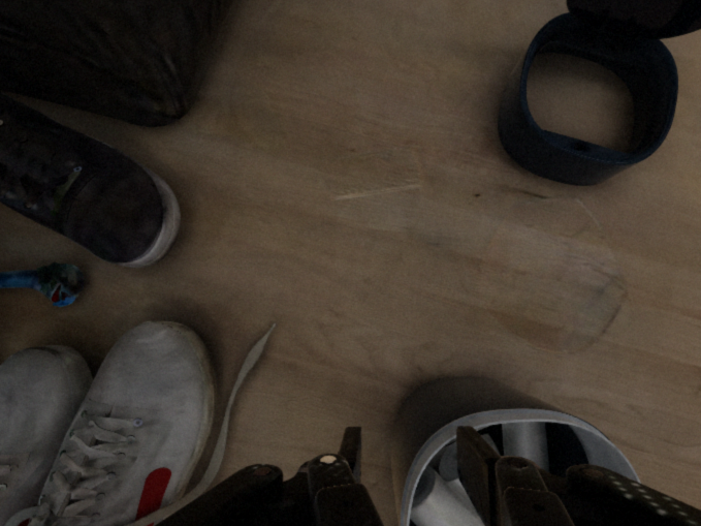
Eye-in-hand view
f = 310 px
fingertip centering move for the dark round container at (433, 395)	Right: 2.8 cm, up: 0.2 cm
remaining fingertip advance to the dark round container at (433, 395)	9.3 cm
end effector to the spot at pixel (24, 289) axial	11.9 cm
the dark shoe at (73, 190) distance along gripper axis	7.2 cm
the white ring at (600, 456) forward distance from tips along the tool axis	5.5 cm
the dark blue container lid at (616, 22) side relative to gripper (left/right)	Right
sideways move to the dark shoe at (73, 190)	Left: 23.7 cm
